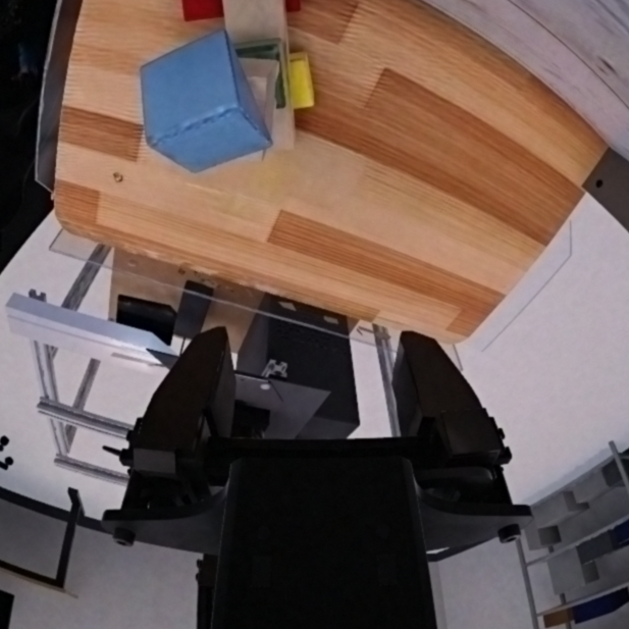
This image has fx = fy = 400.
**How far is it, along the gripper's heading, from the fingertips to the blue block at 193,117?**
About 0.4 inches, forward only.

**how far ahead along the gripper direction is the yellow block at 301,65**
5.0 inches more.

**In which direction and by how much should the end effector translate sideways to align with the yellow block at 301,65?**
Probably 0.2 inches left.

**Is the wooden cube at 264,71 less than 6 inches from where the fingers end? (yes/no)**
yes

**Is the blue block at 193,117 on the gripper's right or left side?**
Left!

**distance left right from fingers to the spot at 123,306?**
For the spot at 123,306: 7.3 inches left.

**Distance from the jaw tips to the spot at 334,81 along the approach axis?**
It's 6.2 inches.

